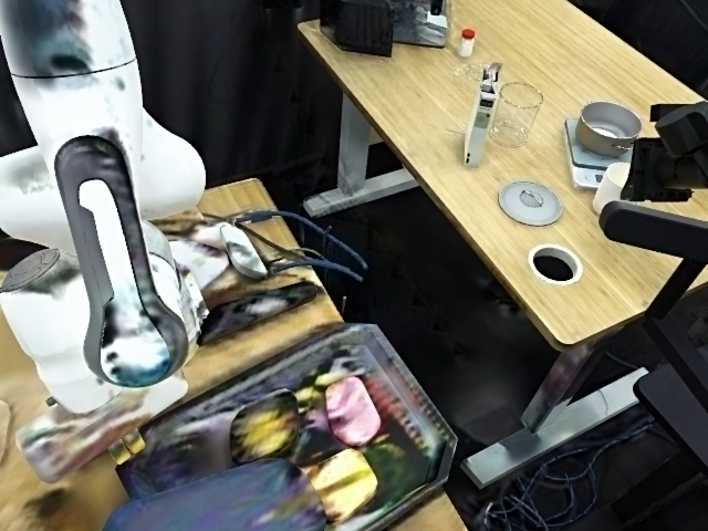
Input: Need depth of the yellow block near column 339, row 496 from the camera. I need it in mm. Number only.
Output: 822
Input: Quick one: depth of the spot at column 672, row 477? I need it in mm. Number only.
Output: 1277
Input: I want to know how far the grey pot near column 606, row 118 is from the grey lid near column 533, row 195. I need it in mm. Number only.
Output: 273
